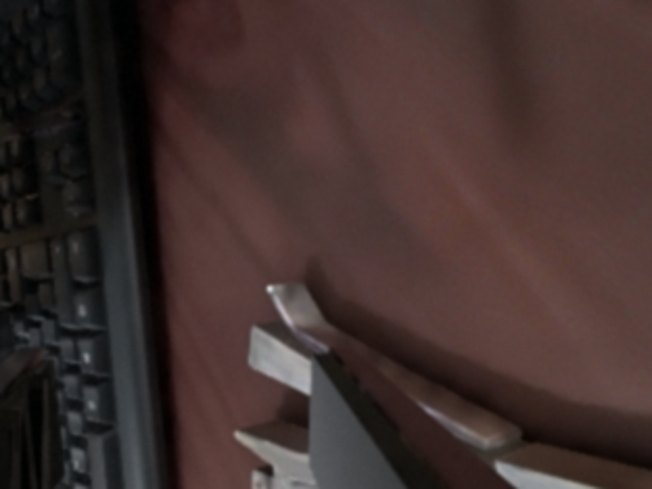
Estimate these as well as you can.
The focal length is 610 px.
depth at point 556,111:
15.5 cm.
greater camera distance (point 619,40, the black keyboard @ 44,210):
The black keyboard @ 44,210.
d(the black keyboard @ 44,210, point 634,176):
27.8 cm.
